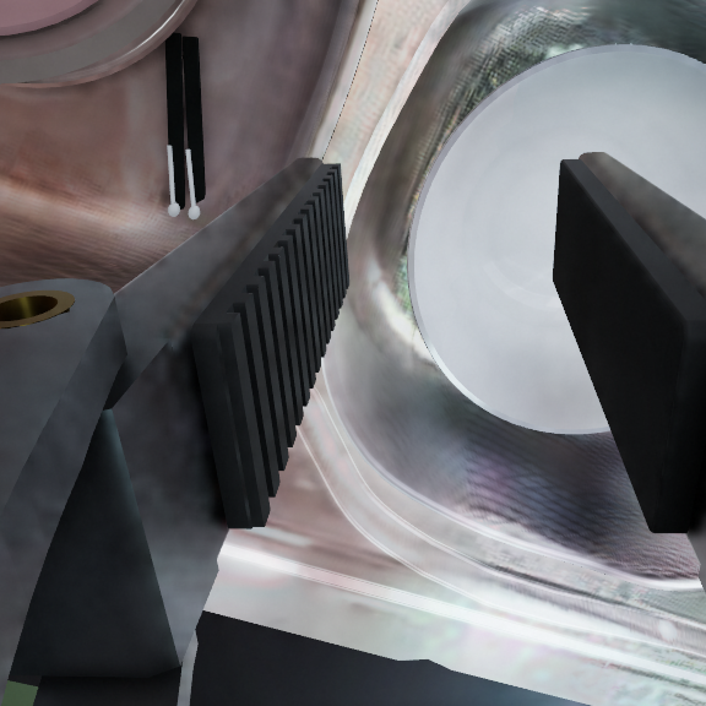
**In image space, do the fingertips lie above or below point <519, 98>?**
below

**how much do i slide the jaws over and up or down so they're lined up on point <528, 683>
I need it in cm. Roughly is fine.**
right 4 / down 26

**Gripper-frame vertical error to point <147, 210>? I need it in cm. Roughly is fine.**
down 7

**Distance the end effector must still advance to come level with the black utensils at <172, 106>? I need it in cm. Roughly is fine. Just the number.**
28

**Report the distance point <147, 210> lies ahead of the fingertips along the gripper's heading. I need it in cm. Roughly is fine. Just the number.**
27

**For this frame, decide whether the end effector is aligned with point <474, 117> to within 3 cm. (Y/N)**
Y

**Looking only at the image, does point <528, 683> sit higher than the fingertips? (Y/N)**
N

